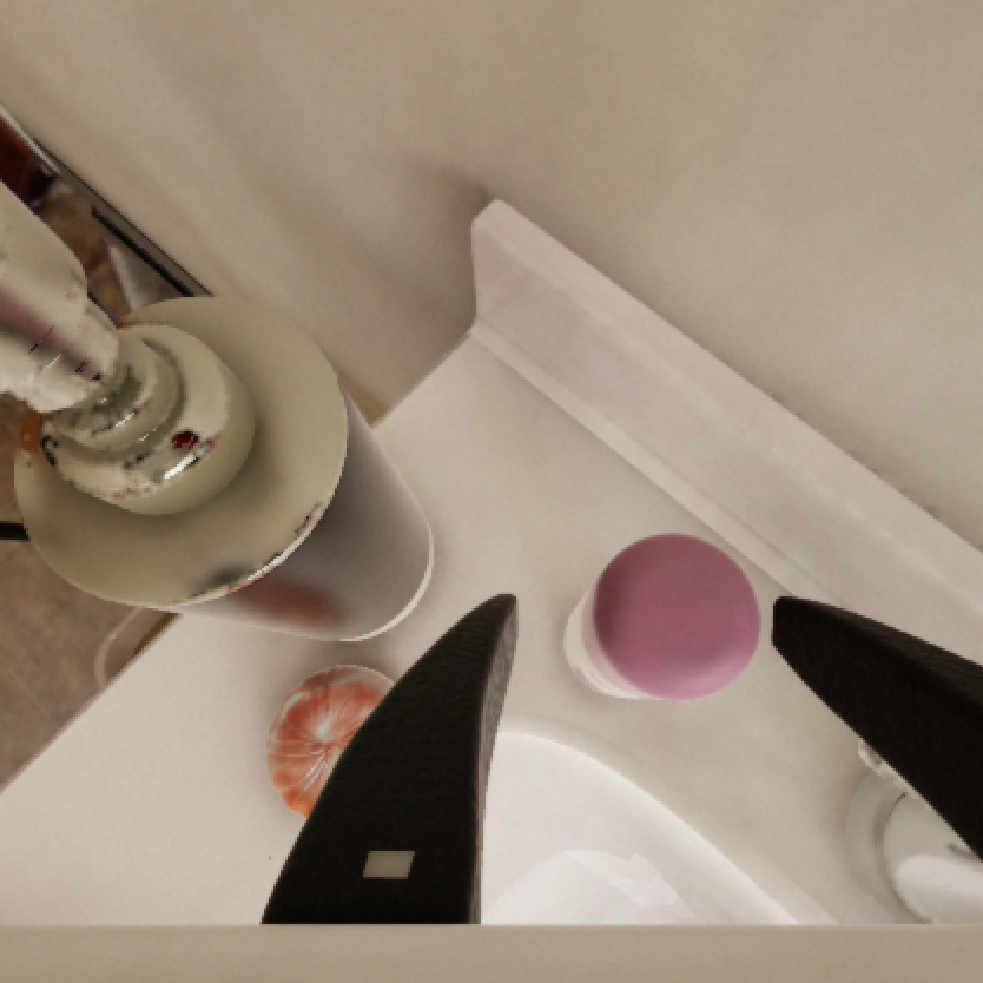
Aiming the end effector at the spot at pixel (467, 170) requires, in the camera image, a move up.
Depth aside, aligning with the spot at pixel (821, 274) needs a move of 0.040m right and 0.082m up.
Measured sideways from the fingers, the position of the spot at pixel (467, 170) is 0.052m left.
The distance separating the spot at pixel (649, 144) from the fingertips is 0.119m.
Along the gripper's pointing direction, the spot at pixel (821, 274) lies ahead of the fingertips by 0.019m.
